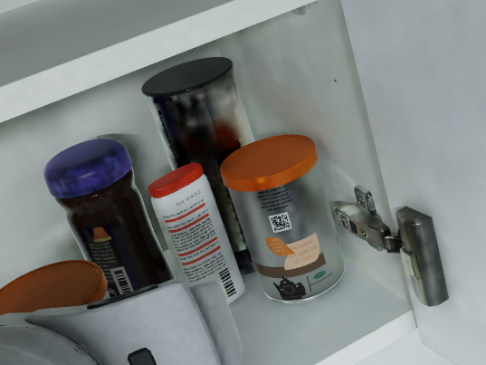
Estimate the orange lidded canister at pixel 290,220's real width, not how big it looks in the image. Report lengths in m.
approximately 0.071 metres

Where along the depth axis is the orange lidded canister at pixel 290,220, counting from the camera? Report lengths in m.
approximately 0.611 metres

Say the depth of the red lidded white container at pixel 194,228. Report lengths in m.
approximately 0.630 metres

